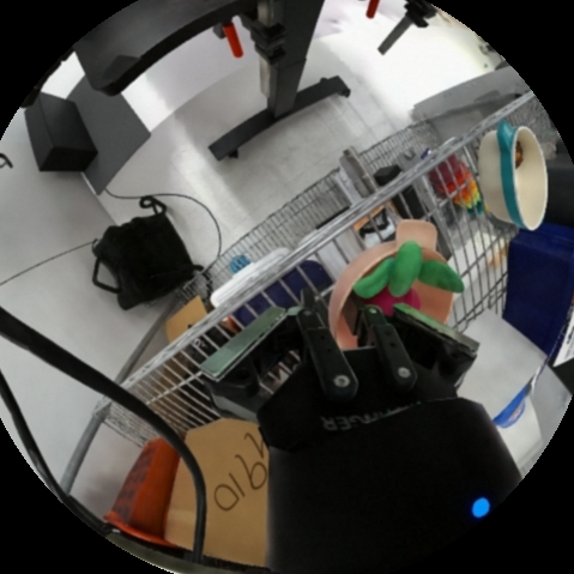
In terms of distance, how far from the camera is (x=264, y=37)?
0.340 feet

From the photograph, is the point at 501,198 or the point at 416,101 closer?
the point at 501,198

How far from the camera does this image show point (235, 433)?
0.755 ft

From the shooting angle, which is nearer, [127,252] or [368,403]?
[368,403]

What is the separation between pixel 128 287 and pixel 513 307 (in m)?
0.916

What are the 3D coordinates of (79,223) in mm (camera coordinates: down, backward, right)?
(-252, -566, -850)

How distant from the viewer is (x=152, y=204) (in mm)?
767

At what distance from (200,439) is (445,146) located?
509 mm

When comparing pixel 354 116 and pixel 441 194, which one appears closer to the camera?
pixel 441 194

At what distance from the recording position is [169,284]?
69.0cm

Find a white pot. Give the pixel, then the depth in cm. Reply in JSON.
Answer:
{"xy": [511, 206], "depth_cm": 12.9}

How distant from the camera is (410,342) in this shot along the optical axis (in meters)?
0.117

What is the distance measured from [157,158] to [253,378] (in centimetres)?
102.6

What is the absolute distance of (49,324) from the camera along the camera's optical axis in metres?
0.320

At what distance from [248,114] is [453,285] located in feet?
3.092

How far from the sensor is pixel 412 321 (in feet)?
0.365

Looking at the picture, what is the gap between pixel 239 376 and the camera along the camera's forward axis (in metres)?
0.080

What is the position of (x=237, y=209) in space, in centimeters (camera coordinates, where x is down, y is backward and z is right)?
(-32.3, -84.1, -20.3)
